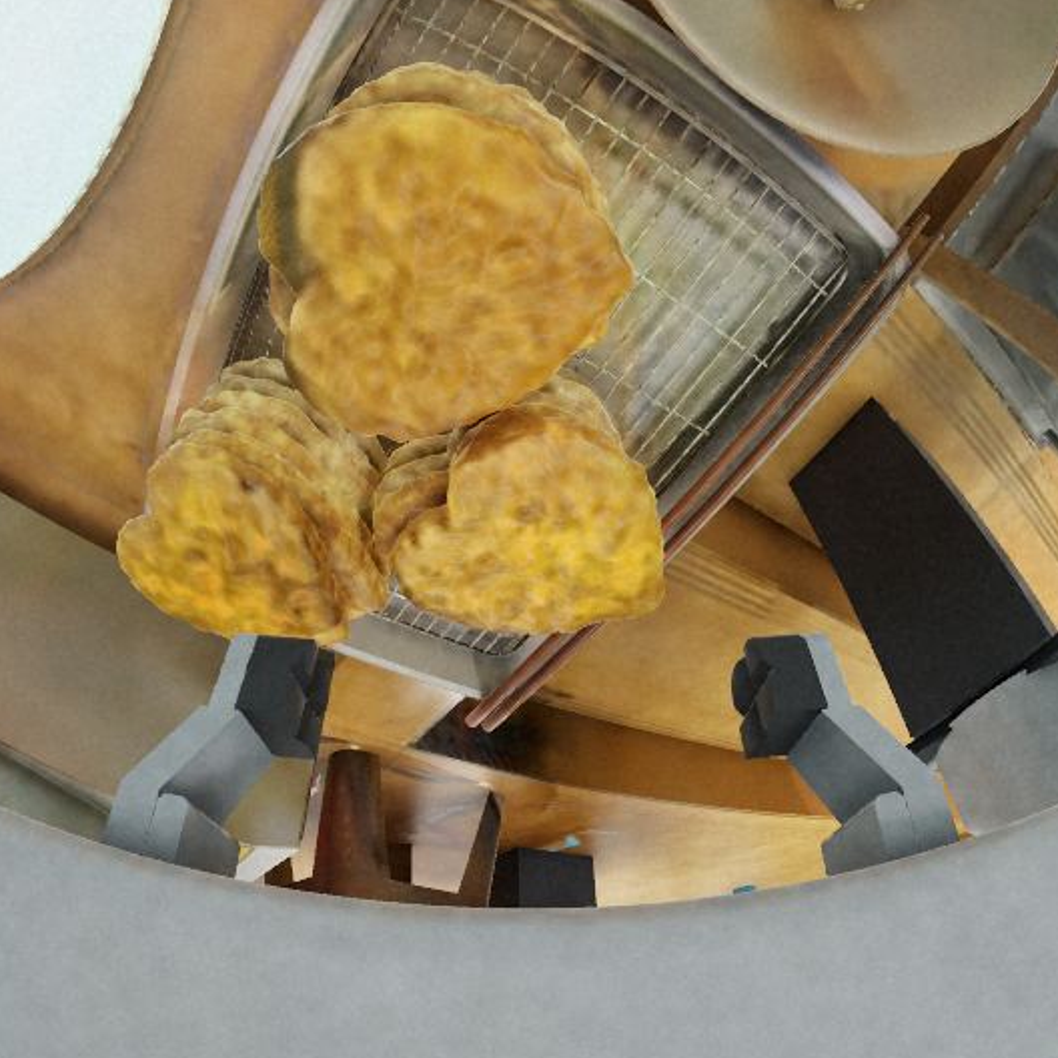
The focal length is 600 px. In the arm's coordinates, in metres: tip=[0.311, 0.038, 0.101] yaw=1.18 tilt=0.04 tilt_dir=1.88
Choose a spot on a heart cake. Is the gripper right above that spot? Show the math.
Heart cake: pixel (451, 283)
Going straight down, the gripper lands at: (517, 339)
Gap right in the picture ≈ -0.022 m
Gap up in the picture ≈ 0.021 m
Picture right, in the arm's axes = (cos(yaw), sin(yaw)) = (cos(1.18), sin(1.18)) = (0.381, 0.925)
Picture up, in the arm's axes = (-sin(yaw), cos(yaw)) = (-0.925, 0.381)
Move = gap right × picture right + gap up × picture up = -0.022 × (0.381, 0.925) + 0.021 × (-0.925, 0.381) = (-0.028, -0.012) m
Goal = tip + move = (0.311, 0.038) + (-0.028, -0.012) = (0.283, 0.026) m
Distance to move = √((-0.028)² + (-0.012)²) = 0.030 m
Lined up (within 0.02 m)? 0.030 ≥ 0.02, so no
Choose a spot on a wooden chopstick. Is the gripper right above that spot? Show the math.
Wooden chopstick: pixel (900, 249)
Going straight down, the gripper lands at: (517, 339)
Gap right in the picture ≈ 0.182 m
Gap up in the picture ≈ 0.034 m
Picture right, in the arm's axes = (cos(yaw), sin(yaw)) = (cos(1.18), sin(1.18)) = (0.381, 0.925)
Picture up, in the arm's axes = (-sin(yaw), cos(yaw)) = (-0.925, 0.381)
Move = gap right × picture right + gap up × picture up = 0.182 × (0.381, 0.925) + 0.034 × (-0.925, 0.381) = (0.038, 0.181) m
Goal = tip + move = (0.311, 0.038) + (0.038, 0.181) = (0.349, 0.219) m
Distance to move = √(0.038² + 0.181²) = 0.185 m
Lined up (within 0.02 m)? 0.185 ≥ 0.02, so no
